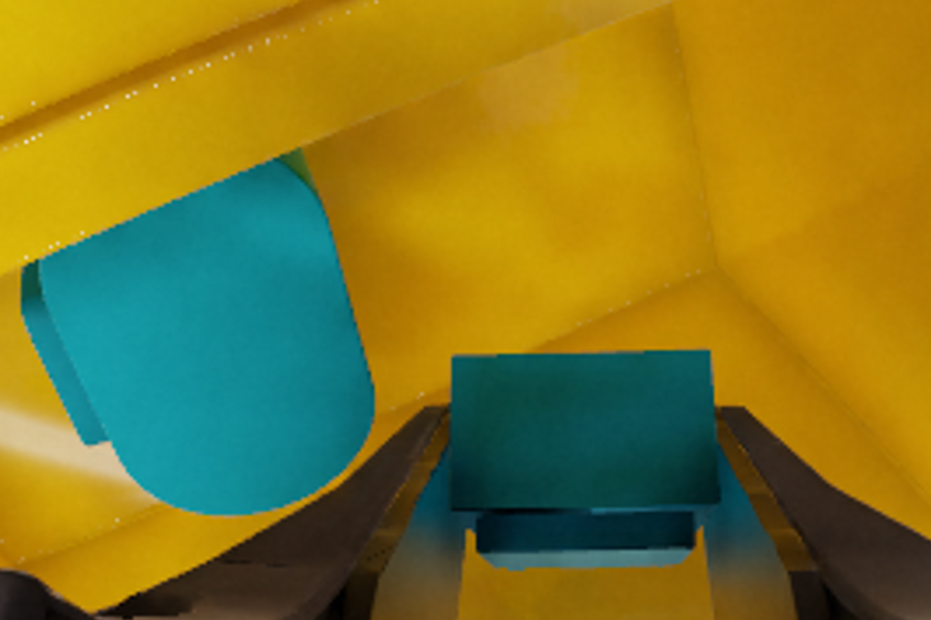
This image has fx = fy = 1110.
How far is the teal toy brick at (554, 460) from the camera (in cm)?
13.2
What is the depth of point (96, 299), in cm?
13.0
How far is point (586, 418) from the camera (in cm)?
13.0
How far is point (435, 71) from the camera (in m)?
0.084
